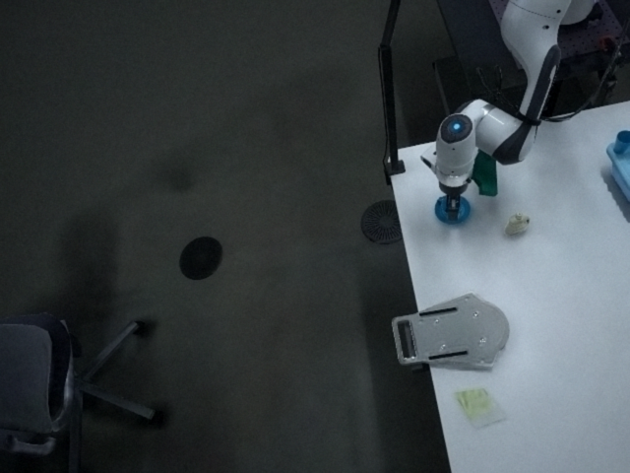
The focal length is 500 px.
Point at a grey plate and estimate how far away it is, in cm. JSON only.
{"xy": [472, 327], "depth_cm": 124.4}
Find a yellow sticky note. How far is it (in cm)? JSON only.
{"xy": [473, 405], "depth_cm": 118.1}
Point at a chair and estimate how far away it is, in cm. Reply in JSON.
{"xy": [45, 377], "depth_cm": 168.0}
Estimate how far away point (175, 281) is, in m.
2.287
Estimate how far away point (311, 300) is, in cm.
210.1
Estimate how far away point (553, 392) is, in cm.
115.9
